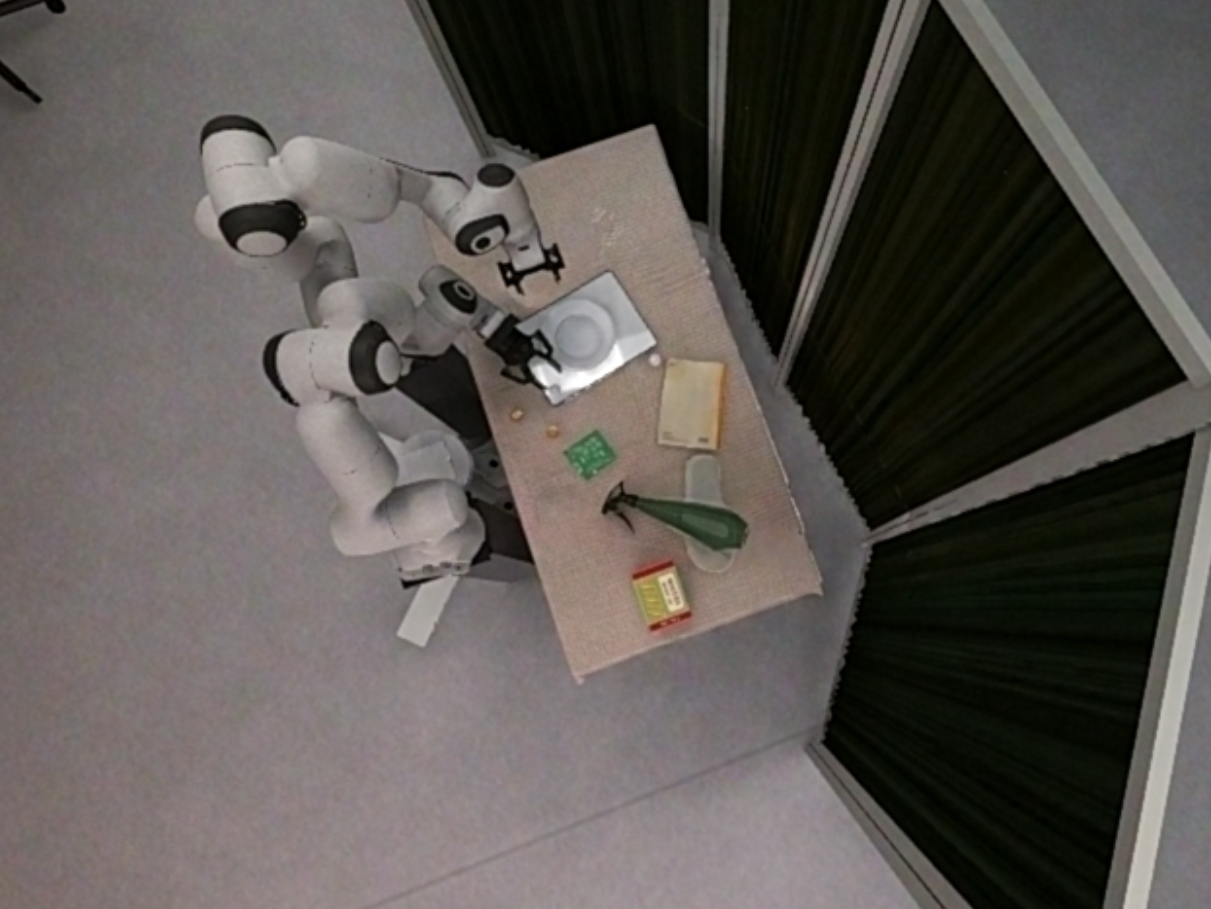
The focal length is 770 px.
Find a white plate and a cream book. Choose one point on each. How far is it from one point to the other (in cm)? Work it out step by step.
White plate: pixel (585, 341), depth ≈ 186.3 cm
Cream book: pixel (682, 425), depth ≈ 183.0 cm
Difference across the image ≈ 31.2 cm
Depth difference = 186.3 − 183.0 = 3.3 cm
Distance = √(difference across the image² + depth difference²) = √(31.2² + 3.3²) = 31.4 cm
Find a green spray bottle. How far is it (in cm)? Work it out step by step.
Location: (705, 528)
Opposite edges: (654, 519), (749, 532)
Size in the image = √((749 − 654)² + (532 − 519)²) = 96 px
True size ≈ 22.4 cm
Distance = focal length × true size ÷ size in the image = 770 × 22.4 ÷ 96 = 179.7 cm
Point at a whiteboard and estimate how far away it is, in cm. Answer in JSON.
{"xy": [620, 308], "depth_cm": 187.7}
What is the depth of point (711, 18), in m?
1.635
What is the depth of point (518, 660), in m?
2.459
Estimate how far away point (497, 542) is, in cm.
187.0
